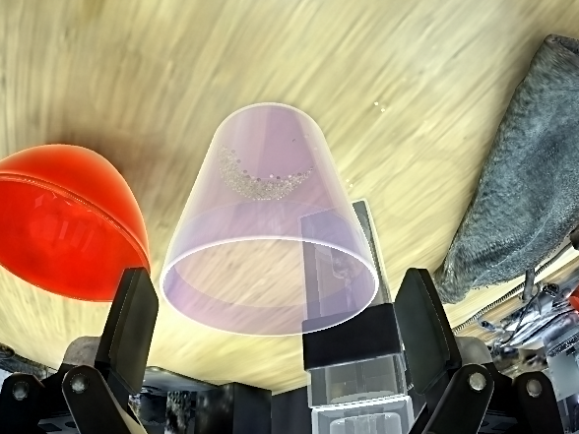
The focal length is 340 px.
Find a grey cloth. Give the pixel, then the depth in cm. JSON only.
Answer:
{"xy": [575, 114], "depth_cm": 12.7}

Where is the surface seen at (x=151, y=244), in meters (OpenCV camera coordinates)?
(-0.099, 0.020, 0.226)

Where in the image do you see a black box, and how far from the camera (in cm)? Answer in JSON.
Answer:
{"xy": [240, 419], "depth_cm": 54.3}

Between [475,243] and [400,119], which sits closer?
[400,119]

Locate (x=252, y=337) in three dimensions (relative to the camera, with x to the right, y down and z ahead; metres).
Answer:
(-0.043, 0.142, 0.376)

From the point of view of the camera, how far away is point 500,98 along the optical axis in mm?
142

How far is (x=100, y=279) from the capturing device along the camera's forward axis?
185mm

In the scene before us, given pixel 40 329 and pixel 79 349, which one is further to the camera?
pixel 40 329

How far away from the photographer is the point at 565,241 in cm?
25.3

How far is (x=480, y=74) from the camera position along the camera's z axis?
0.13 metres

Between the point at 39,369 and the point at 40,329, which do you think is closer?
the point at 40,329

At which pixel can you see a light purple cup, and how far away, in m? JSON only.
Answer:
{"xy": [268, 215], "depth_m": 0.089}

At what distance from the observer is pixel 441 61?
0.13m

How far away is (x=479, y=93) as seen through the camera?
0.462 feet

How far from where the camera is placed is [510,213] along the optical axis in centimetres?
18.2

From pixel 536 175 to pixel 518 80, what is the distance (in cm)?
6.0

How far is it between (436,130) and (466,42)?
0.164 ft

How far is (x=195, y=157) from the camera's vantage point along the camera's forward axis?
168mm

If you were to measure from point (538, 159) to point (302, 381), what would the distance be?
567 mm

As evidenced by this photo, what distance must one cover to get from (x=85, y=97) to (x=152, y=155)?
0.05 metres

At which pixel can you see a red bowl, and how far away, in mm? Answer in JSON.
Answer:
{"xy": [74, 196], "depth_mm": 109}
